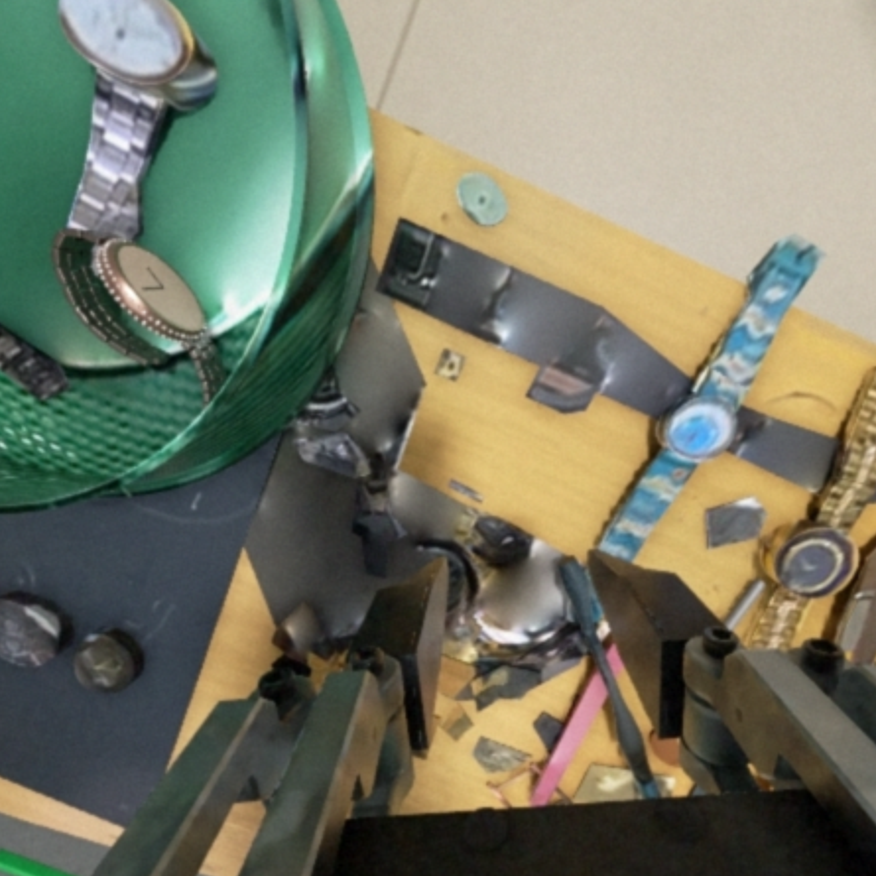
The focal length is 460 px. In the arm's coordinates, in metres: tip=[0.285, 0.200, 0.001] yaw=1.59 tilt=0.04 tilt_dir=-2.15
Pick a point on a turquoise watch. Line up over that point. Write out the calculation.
Turquoise watch: at (682, 432)
Spot straight below the gripper: (510, 496)
Offset right in the image ≈ 0.071 m
Offset up in the image ≈ 0.027 m
Image right, in the arm's axes = (cos(yaw), sin(yaw)) = (cos(1.59), sin(1.59)) = (-0.019, 1.000)
Image up, in the arm's axes = (-sin(yaw), cos(yaw)) = (-1.000, -0.019)
Move = offset right × image right + offset up × image up = 0.071 × (-0.019, 1.000) + 0.027 × (-1.000, -0.019) = (-0.028, 0.070) m
New position = tip + move = (0.285, 0.200) + (-0.028, 0.070) = (0.257, 0.270) m
Length of the move = √((-0.028)² + 0.070²) = 0.075 m
Lined up already (within 0.02 m)? 0.075 ≥ 0.02, so no
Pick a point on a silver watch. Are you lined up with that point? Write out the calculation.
Silver watch: at (132, 54)
Spot straight below the gripper: (510, 496)
Offset right in the image ≈ -0.121 m
Offset up in the image ≈ 0.169 m
Image right, in the arm's axes = (cos(yaw), sin(yaw)) = (cos(1.59), sin(1.59)) = (-0.019, 1.000)
Image up, in the arm's axes = (-sin(yaw), cos(yaw)) = (-1.000, -0.019)
Move = offset right × image right + offset up × image up = -0.121 × (-0.019, 1.000) + 0.169 × (-1.000, -0.019) = (-0.167, -0.124) m
New position = tip + move = (0.285, 0.200) + (-0.167, -0.124) = (0.118, 0.076) m
Length of the move = √((-0.167)² + (-0.124)²) = 0.208 m
Lined up (within 0.02 m)? 0.208 ≥ 0.02, so no
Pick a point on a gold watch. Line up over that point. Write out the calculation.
Gold watch: at (798, 563)
Spot straight below the gripper: (510, 496)
Offset right in the image ≈ 0.124 m
Offset up in the image ≈ -0.035 m
Image right, in the arm's axes = (cos(yaw), sin(yaw)) = (cos(1.59), sin(1.59)) = (-0.019, 1.000)
Image up, in the arm's axes = (-sin(yaw), cos(yaw)) = (-1.000, -0.019)
Move = offset right × image right + offset up × image up = 0.124 × (-0.019, 1.000) + (-0.035) × (-1.000, -0.019) = (0.033, 0.125) m
New position = tip + move = (0.285, 0.200) + (0.033, 0.125) = (0.318, 0.325) m
Length of the move = √(0.033² + 0.125²) = 0.129 m
Lined up already (within 0.02 m)? 0.129 ≥ 0.02, so no
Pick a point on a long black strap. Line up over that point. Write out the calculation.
Long black strap: at (426, 276)
Spot straight below the gripper: (510, 496)
Offset right in the image ≈ -0.030 m
Offset up in the image ≈ 0.096 m
Image right, in the arm's axes = (cos(yaw), sin(yaw)) = (cos(1.59), sin(1.59)) = (-0.019, 1.000)
Image up, in the arm's axes = (-sin(yaw), cos(yaw)) = (-1.000, -0.019)
Move = offset right × image right + offset up × image up = -0.030 × (-0.019, 1.000) + 0.096 × (-1.000, -0.019) = (-0.095, -0.032) m
New position = tip + move = (0.285, 0.200) + (-0.095, -0.032) = (0.190, 0.168) m
Length of the move = √((-0.095)² + (-0.032)²) = 0.100 m
Lined up already (within 0.02 m)? 0.100 ≥ 0.02, so no
